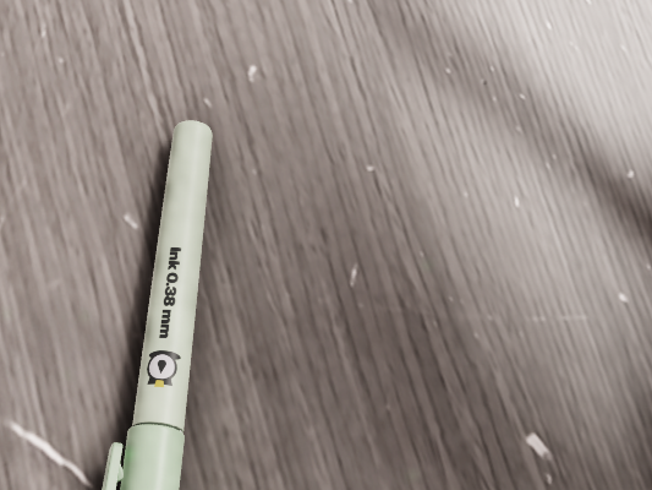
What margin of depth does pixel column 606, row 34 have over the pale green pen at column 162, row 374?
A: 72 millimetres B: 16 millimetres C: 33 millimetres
A
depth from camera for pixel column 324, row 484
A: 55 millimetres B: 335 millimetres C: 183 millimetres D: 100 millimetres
B
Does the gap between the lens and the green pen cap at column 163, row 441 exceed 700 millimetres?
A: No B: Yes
A
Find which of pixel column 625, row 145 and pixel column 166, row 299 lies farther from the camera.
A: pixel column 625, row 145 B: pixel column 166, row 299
A
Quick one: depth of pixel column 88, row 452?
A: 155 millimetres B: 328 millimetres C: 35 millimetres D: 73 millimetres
B
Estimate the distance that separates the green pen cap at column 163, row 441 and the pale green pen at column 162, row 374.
16 millimetres.
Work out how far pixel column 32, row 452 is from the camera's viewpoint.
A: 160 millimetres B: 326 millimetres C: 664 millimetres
B
